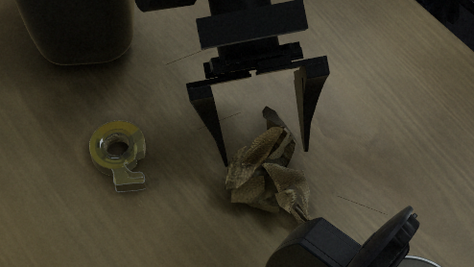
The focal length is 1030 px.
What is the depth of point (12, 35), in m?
1.136
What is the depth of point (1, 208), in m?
1.015
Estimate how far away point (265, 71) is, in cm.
89.8
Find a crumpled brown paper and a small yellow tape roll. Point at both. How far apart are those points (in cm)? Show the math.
Crumpled brown paper: at (272, 165), depth ≈ 98.1 cm
Small yellow tape roll: at (132, 132), depth ≈ 103.4 cm
Difference in the image plane ≈ 13.7 cm
Depth difference = 103.4 - 98.1 = 5.3 cm
Distance = sqrt(difference in the image plane^2 + depth difference^2) = sqrt(13.7^2 + 5.3^2) = 14.7 cm
